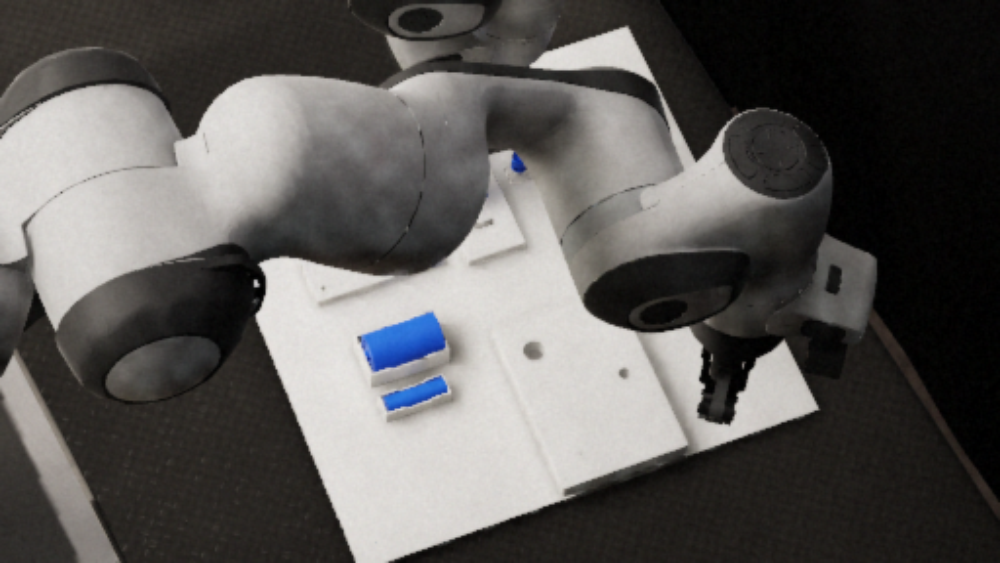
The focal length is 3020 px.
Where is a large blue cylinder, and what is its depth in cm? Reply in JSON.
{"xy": [424, 337], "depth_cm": 234.6}
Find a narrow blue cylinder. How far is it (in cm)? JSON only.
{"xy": [409, 401], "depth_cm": 234.0}
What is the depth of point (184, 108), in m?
2.48
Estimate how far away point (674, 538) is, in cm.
231.2
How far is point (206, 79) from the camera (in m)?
2.50
